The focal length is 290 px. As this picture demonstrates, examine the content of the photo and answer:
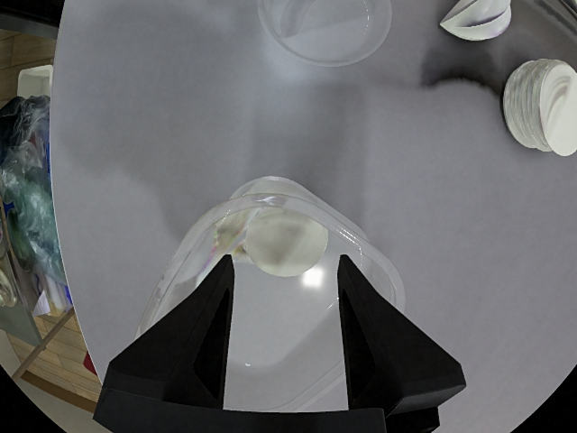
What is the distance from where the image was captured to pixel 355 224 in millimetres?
152

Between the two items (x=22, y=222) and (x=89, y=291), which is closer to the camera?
(x=89, y=291)

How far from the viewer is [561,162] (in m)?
0.139

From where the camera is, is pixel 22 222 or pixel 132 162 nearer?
pixel 132 162

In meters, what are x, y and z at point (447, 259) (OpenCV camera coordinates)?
(0.098, 0.027, 0.161)

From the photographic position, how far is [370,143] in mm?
138

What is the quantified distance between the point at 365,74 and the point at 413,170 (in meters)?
0.055

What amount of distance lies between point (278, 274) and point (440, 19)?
165 mm

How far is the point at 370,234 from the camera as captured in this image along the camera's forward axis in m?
0.155

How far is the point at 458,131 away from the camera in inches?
5.31

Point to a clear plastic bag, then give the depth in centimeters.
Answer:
(22, 160), 64.2 centimeters

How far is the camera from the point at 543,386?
23.3cm

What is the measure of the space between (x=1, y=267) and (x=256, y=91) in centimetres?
106.1

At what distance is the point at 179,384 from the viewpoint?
0.064 m

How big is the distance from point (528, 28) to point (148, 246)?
0.272 meters

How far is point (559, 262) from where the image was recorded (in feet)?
0.544

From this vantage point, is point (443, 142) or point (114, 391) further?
point (443, 142)

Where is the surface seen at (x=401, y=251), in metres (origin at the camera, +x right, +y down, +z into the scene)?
(0.065, 0.020, 0.158)
